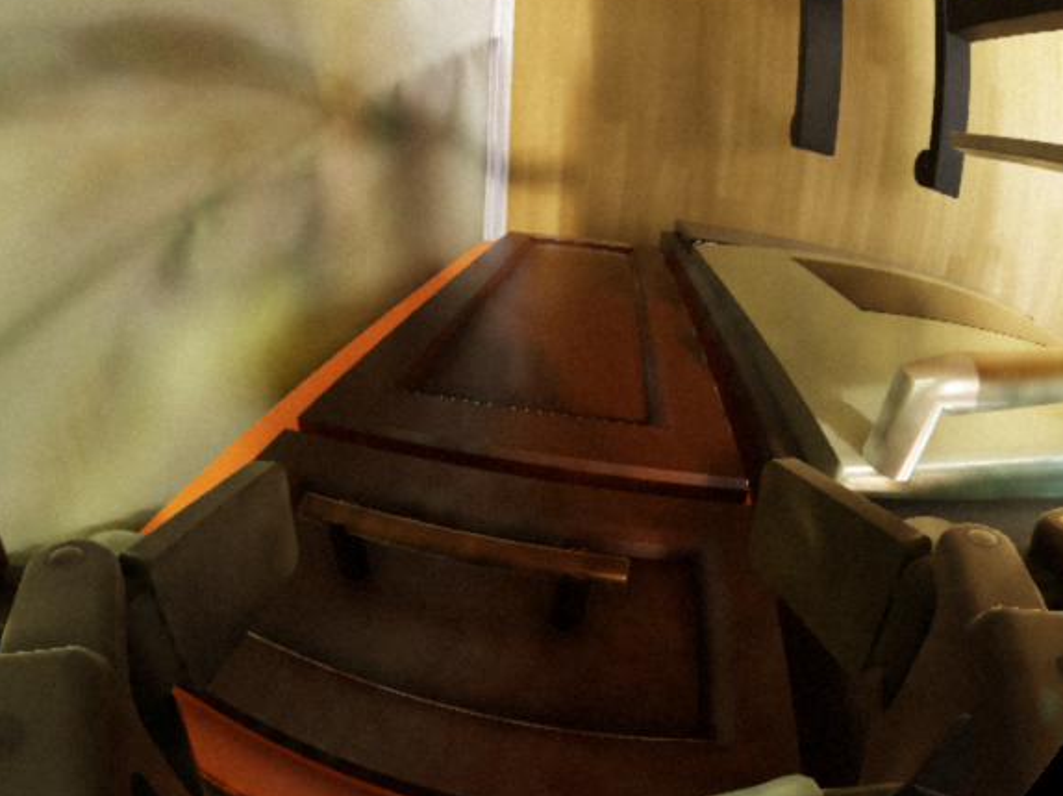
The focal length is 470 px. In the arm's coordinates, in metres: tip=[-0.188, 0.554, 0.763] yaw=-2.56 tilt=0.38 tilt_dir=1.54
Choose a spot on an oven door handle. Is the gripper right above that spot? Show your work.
Oven door handle: at (889, 426)
Spot straight below the gripper: (603, 184)
Offset right in the picture ≈ 0.144 m
Offset up in the picture ≈ -0.029 m
Picture right, in the arm's axes = (cos(yaw), sin(yaw)) = (cos(-2.56), sin(-2.56)) = (-0.836, -0.549)
Picture up, in the arm's axes = (-sin(yaw), cos(yaw)) = (0.549, -0.836)
Move = offset right * picture right + offset up * picture up = 0.144 * (-0.836, -0.549) + (-0.029) * (0.549, -0.836) = (-0.136, -0.055) m
Goal = tip + move = (-0.188, 0.554) + (-0.136, -0.055) = (-0.324, 0.499) m
Distance to move = sqrt((-0.136)^2 + (-0.055)^2) = 0.147 m
Lined up (within 0.02 m)? 0.147 >= 0.02, so no
